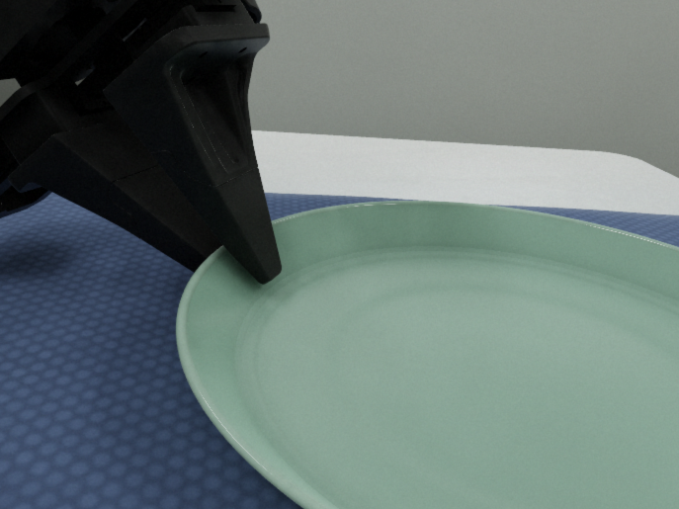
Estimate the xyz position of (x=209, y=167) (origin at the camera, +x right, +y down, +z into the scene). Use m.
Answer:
(-0.037, -0.025, 0.189)

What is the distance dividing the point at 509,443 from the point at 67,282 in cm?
16.1

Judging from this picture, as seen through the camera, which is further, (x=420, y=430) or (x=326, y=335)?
(x=326, y=335)

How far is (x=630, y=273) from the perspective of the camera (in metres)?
0.257

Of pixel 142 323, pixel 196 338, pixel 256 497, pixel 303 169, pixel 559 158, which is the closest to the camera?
pixel 256 497

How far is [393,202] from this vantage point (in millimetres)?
271

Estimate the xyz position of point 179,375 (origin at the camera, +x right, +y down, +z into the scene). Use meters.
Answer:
(-0.045, 0.034, 0.187)

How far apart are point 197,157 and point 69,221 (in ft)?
0.456

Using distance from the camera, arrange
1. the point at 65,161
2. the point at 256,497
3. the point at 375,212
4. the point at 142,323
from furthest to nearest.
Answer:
1. the point at 375,212
2. the point at 142,323
3. the point at 65,161
4. the point at 256,497

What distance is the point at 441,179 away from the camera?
0.627 m

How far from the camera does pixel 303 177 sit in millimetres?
594

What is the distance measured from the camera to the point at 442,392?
183mm

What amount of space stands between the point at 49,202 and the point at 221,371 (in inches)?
7.79

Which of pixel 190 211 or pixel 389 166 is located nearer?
pixel 190 211

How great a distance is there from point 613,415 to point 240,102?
142 millimetres

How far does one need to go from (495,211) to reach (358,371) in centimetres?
11.8

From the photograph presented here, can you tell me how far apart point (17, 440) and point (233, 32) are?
0.402 feet

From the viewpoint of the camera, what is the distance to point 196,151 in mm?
184

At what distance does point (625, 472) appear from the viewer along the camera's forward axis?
16.1 cm

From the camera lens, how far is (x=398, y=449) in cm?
15.9

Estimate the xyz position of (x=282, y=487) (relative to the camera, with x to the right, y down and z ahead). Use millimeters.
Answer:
(-10, 42, 118)

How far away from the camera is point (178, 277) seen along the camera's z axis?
249 mm

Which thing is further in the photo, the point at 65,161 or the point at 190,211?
the point at 190,211
